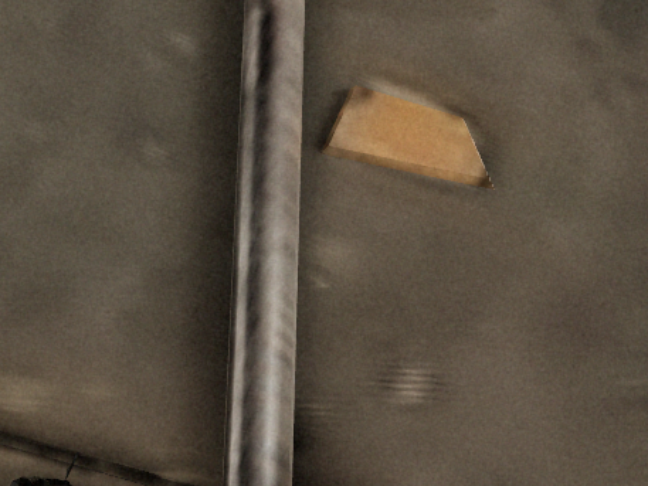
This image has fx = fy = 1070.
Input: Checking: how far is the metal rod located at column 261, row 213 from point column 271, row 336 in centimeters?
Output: 1.3 cm
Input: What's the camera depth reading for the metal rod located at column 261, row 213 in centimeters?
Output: 10.9 cm
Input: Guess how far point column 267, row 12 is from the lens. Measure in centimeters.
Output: 11.6 cm
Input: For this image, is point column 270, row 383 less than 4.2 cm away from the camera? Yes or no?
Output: no
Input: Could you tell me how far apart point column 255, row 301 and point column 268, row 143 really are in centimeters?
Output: 1.7 cm
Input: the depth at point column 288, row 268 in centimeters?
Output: 10.9 cm
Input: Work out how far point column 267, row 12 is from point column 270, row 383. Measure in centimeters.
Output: 4.1 cm
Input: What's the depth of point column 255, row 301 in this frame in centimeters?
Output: 10.6 cm
